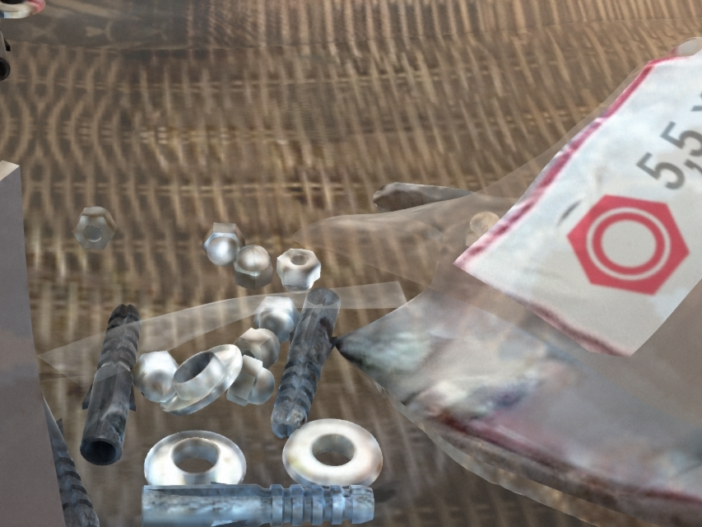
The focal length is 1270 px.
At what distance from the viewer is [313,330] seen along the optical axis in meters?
0.34

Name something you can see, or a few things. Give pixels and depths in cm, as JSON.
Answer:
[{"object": "cap nut", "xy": [295, 262], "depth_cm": 36.3}, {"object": "bright washer", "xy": [318, 440], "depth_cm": 30.9}, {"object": "wall plug", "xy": [275, 501], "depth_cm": 28.7}, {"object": "silver washer", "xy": [188, 380], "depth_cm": 32.2}]

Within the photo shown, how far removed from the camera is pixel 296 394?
1.039 feet

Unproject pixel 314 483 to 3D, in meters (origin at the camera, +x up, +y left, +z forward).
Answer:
(-0.052, 0.008, 0.297)

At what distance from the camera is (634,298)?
30.2cm

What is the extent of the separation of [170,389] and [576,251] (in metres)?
0.11

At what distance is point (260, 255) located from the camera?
36.2 cm

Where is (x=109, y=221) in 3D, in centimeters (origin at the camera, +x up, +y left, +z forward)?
(1.2, 7.1, 37.1)

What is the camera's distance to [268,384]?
320mm

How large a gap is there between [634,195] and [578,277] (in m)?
0.03

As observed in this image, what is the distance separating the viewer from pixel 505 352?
13.37 inches

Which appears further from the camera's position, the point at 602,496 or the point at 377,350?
the point at 377,350

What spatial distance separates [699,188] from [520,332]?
61mm

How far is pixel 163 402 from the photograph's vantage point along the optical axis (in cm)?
32.0

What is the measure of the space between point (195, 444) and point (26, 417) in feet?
0.37

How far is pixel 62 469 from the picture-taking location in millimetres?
290

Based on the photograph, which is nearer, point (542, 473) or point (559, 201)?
point (542, 473)

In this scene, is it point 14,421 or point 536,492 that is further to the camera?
point 536,492
